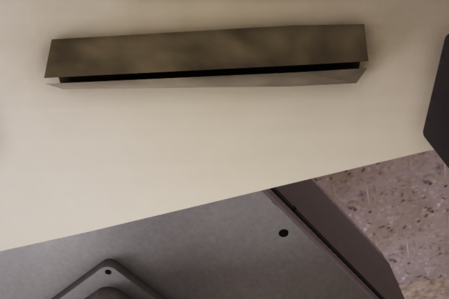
Operator: The gripper needs to line up with the long thin bar seen at 273,50; what side-to-side move does that take? (in mm) Count right as positive.
Robot: 13
Operator: I'm aiming for point 286,42: left or right from here?
Robot: right
Operator: Which way to point 120,267 from the tool tip, left or right?
Robot: left
Operator: State the distance between the gripper fingertips and point 232,210. (in mm)
Robot: 367
